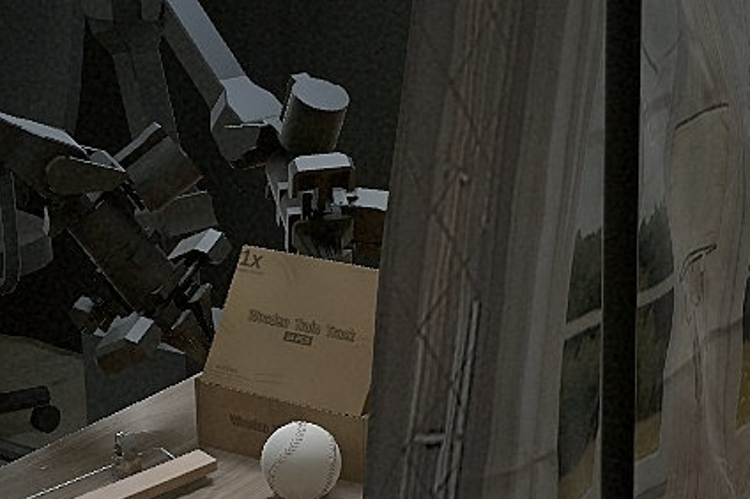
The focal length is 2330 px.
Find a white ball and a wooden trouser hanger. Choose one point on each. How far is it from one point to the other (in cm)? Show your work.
White ball: pixel (294, 448), depth ≈ 210.3 cm
Wooden trouser hanger: pixel (151, 483), depth ≈ 213.3 cm
Offset across the image ≈ 13.8 cm
Depth offset = 213.3 - 210.3 = 3.0 cm
Total distance = √(offset across the image² + depth offset²) = √(13.8² + 3.0²) = 14.1 cm
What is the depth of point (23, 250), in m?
4.089
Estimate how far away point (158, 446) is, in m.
2.264
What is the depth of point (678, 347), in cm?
163.8
